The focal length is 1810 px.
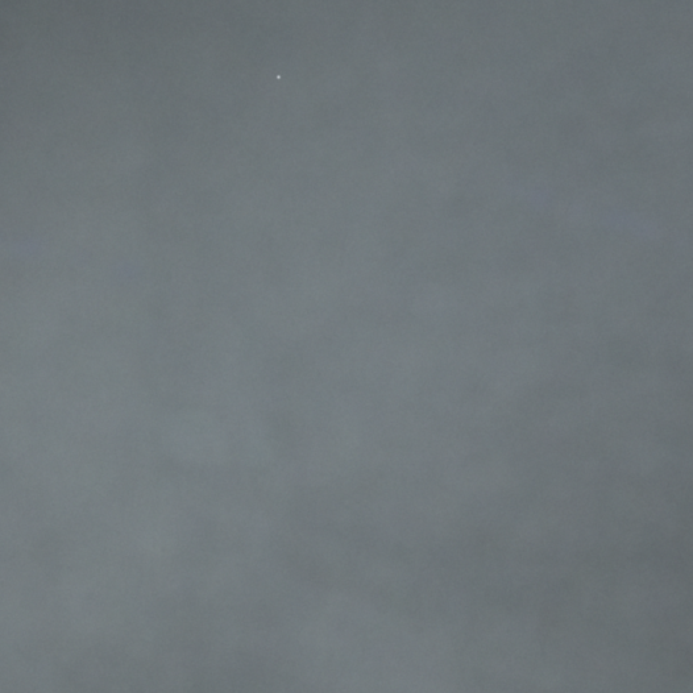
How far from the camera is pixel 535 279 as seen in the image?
0.970 ft

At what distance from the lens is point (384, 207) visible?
297mm

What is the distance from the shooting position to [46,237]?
11.75 inches

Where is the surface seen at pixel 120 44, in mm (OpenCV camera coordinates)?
(-37, -49, 300)

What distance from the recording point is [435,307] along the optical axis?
296 millimetres

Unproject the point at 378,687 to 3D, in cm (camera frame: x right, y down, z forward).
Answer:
(0.5, 5.6, 29.3)

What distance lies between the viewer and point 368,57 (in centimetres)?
29.8

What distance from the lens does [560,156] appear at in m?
0.296

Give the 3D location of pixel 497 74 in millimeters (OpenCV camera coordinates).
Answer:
(24, -43, 297)

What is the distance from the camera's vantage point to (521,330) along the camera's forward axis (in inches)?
11.62

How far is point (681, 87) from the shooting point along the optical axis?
296mm

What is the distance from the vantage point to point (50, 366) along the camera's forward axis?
0.975ft
